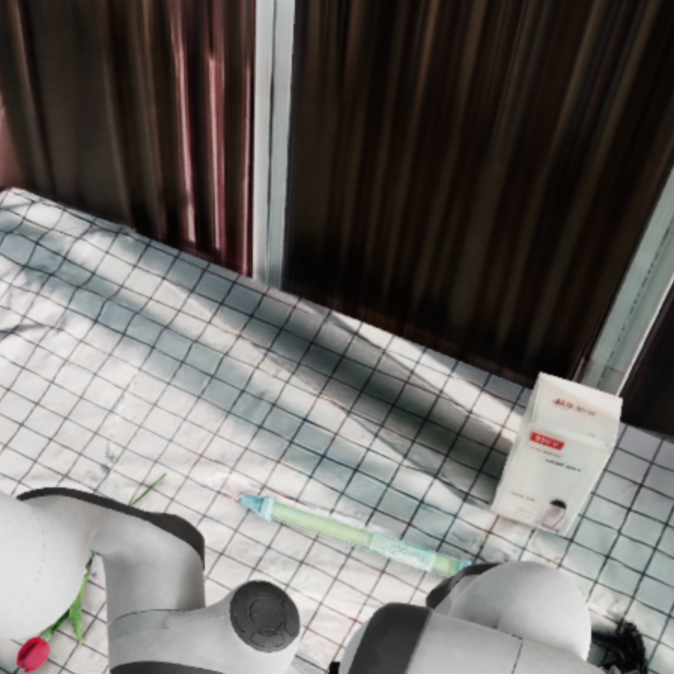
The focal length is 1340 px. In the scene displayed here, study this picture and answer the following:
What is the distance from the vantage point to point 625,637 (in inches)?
64.57

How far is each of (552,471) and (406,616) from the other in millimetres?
735

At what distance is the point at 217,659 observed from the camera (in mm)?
1198

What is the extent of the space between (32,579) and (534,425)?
2.397 ft

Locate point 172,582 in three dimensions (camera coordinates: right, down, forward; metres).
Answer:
(-0.152, 0.229, 1.227)

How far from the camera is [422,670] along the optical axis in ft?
2.924

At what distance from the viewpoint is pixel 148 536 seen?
123.1cm

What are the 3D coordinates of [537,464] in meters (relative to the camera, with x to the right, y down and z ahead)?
(0.237, 0.152, 1.623)

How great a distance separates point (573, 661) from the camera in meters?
0.927

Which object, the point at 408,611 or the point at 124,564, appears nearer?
the point at 408,611

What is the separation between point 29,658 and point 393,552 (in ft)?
1.539

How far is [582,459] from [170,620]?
59.0cm

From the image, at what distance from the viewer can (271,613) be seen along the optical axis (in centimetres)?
120.7

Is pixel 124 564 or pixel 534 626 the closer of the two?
pixel 534 626

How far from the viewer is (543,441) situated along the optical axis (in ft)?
5.194

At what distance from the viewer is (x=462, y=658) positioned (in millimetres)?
895
